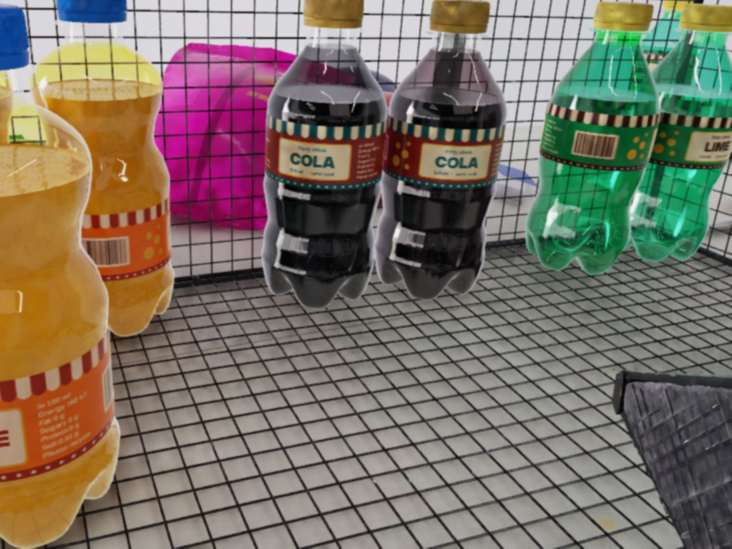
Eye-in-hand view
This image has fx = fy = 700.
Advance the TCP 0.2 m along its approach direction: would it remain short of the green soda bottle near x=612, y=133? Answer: yes
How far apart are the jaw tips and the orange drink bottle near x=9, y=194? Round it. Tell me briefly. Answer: Approximately 0.11 m.
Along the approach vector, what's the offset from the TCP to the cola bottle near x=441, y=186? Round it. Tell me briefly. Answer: Approx. 0.27 m.
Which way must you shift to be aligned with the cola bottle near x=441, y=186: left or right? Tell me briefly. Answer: Easy: right.
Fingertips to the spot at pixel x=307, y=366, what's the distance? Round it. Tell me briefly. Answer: I estimate 0.24 m.
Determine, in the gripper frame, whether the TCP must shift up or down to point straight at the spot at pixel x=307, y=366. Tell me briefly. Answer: It's down.
